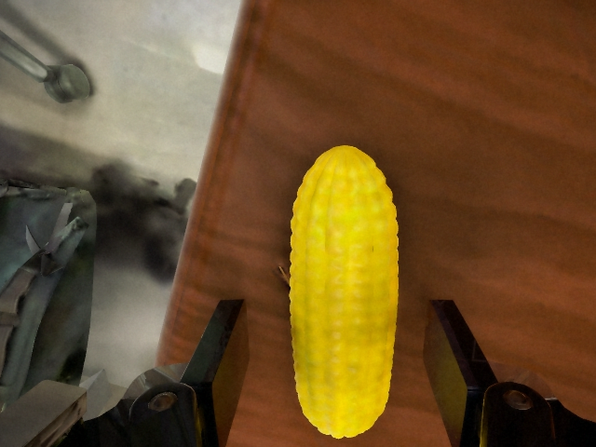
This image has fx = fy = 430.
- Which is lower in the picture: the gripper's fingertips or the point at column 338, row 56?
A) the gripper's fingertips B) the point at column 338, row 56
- A)
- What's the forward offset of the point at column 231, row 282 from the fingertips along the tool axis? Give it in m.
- 0.010 meters
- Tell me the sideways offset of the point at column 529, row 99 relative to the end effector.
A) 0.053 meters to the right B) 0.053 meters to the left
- A)
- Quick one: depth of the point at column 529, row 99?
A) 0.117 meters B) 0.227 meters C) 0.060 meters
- A)
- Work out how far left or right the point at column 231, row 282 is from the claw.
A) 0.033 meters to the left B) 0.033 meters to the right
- A)
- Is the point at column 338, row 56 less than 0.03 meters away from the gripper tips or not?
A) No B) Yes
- A)
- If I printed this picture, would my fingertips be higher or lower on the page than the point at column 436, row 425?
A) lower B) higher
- B)
